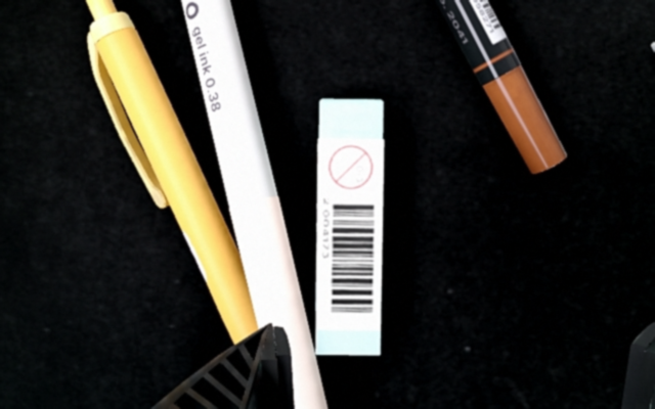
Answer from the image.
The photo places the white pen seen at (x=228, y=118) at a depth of 16.5 cm.
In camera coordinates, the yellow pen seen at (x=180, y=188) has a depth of 17.0 cm.
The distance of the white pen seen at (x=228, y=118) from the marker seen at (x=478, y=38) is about 6.1 cm.
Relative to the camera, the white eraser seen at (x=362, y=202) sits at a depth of 16.7 cm.
